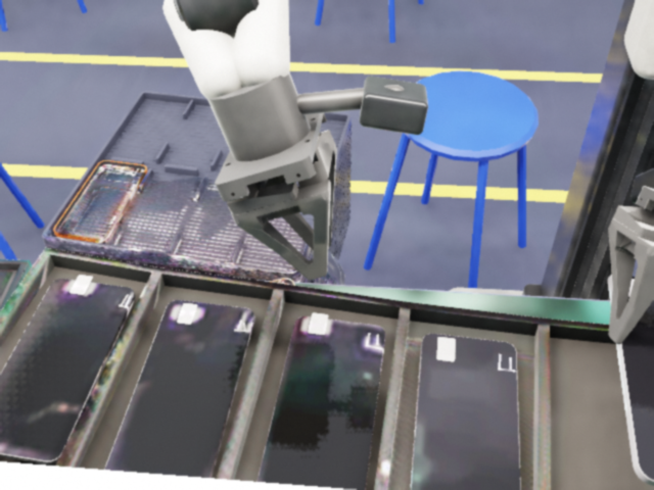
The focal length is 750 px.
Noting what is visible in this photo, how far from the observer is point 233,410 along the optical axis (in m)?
0.561

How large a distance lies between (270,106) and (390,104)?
76 mm

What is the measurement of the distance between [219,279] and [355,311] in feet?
0.384

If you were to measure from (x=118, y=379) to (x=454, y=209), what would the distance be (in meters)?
1.633

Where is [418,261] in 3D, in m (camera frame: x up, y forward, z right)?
(-0.044, 1.979, 0.241)

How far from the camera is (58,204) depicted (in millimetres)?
2150

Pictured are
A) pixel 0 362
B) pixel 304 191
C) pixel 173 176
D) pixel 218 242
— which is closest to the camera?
pixel 304 191

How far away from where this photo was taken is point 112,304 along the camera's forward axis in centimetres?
62.2

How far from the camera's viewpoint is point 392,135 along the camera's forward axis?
2343mm

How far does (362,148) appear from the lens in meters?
2.301

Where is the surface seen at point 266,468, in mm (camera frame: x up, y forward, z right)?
(-155, 521, -42)

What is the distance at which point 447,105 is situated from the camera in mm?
1649

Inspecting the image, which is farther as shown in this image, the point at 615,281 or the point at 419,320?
the point at 419,320

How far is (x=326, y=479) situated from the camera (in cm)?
51.6

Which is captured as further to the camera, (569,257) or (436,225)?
(436,225)

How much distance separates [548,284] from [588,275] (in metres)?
0.125

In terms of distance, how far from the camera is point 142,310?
60.7 cm

